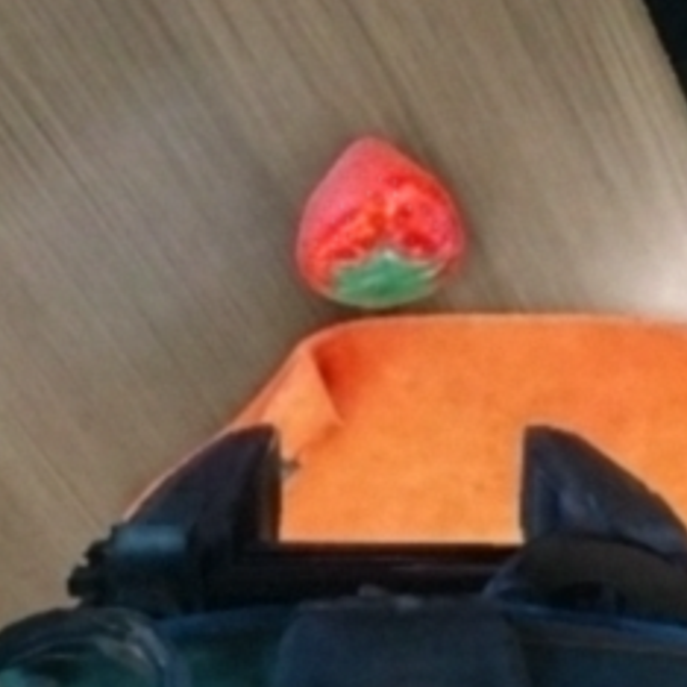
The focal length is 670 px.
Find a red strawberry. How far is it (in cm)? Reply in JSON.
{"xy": [374, 218], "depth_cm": 15.1}
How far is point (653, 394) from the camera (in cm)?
20.4
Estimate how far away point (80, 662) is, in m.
0.083
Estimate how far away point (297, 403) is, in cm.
19.3
